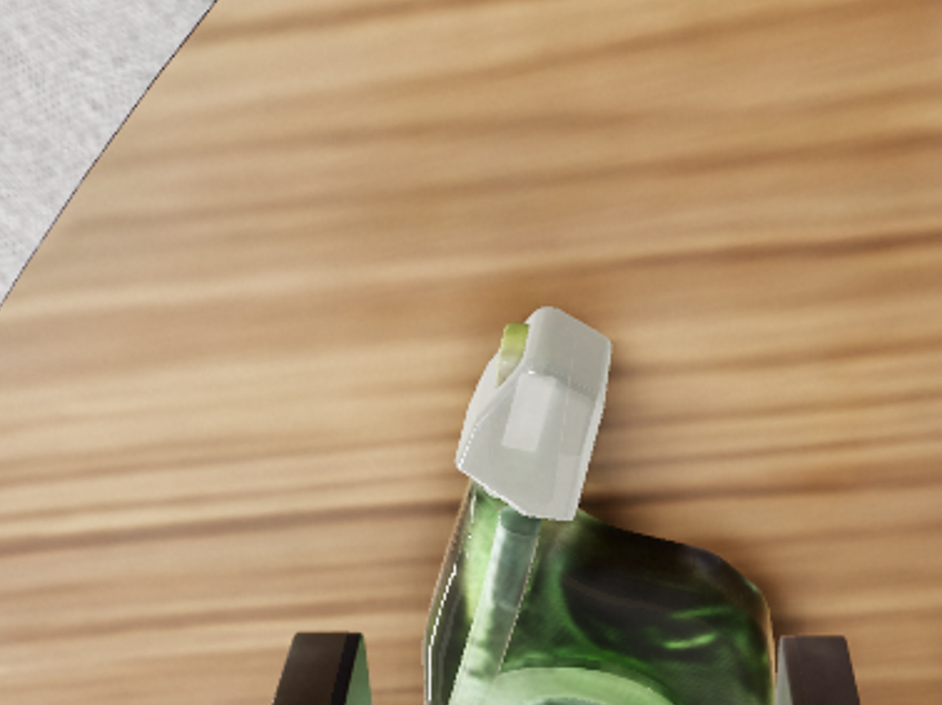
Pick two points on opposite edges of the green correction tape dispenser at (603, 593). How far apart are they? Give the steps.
True size ~ 3.9 cm
Endpoints: (441, 564), (769, 623)
Size in pixels = sqrt((769 - 441)**2 + (623 - 564)**2) = 333 px
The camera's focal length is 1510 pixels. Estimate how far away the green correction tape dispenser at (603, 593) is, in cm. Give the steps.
Distance from the camera = focal length * true size / size in pixels = 1510 * 3.9 / 333 = 17.7 cm
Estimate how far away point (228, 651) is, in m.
0.20
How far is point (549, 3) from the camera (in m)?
0.14
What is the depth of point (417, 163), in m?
0.15
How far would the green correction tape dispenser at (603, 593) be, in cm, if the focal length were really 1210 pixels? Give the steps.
Distance from the camera = focal length * true size / size in pixels = 1210 * 3.9 / 333 = 14.2 cm
